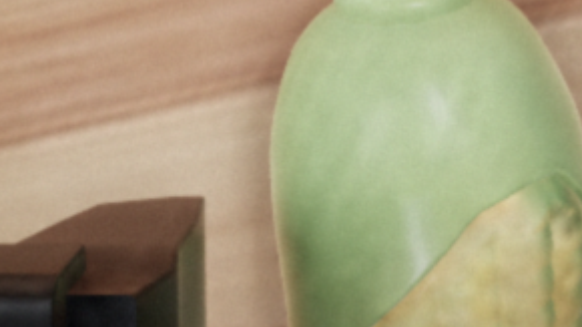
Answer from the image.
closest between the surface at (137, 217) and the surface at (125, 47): the surface at (137, 217)
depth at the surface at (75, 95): 18 centimeters
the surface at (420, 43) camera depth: 15 centimeters
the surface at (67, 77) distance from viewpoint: 18 centimeters
